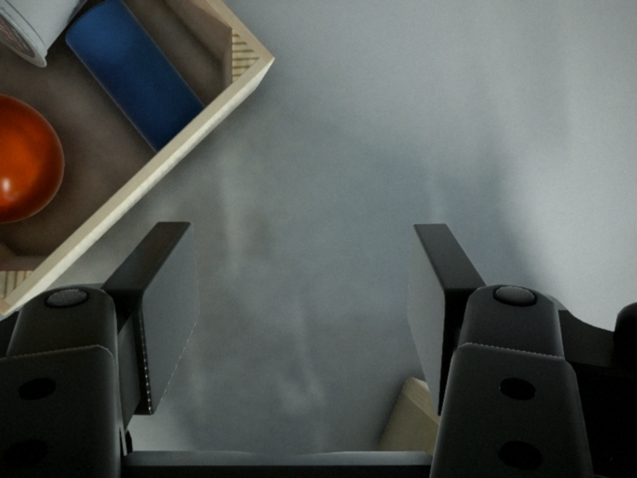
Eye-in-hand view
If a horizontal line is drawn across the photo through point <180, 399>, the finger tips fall above it.
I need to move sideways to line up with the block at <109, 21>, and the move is 0.078 meters left.
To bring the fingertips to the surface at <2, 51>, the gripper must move 0.130 meters left, 0.039 meters up and 0.146 meters forward.
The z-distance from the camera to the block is 0.235 meters.
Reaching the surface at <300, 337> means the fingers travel 0.005 meters left, 0.094 meters down and 0.141 meters forward.
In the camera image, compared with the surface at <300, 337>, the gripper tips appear higher.
